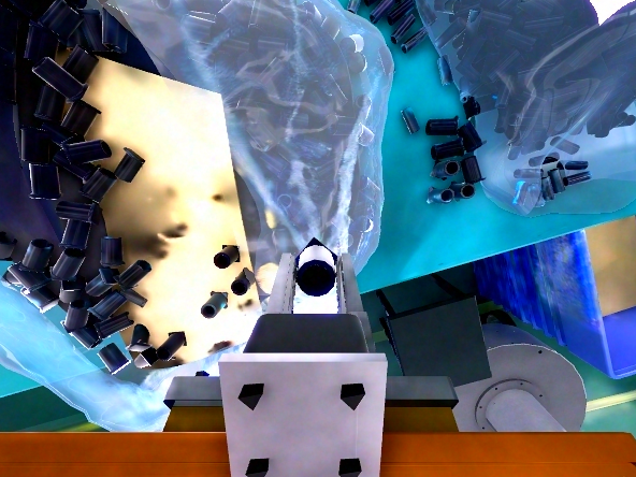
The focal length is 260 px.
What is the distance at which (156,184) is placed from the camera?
1.001 feet

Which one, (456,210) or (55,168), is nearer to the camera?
(55,168)

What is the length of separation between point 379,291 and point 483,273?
0.512 m

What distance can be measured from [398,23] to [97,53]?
1.150 ft

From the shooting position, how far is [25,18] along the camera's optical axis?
0.249 meters

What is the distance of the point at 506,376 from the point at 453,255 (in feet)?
2.732

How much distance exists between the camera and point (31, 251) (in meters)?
0.292

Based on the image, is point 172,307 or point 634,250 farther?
point 634,250

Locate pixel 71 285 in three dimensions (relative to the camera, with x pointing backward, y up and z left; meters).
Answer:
(-0.305, -0.054, 0.284)

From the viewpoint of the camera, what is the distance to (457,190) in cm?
32.5

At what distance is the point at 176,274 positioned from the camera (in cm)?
32.7

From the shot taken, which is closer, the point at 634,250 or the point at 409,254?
the point at 409,254

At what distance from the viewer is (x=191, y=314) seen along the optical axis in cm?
33.8

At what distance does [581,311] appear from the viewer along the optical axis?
64.5 centimetres

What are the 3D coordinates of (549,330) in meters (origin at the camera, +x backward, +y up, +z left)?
(-0.809, -0.293, -0.739)

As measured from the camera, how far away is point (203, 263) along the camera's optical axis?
32.4cm

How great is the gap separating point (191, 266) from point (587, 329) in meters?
0.927
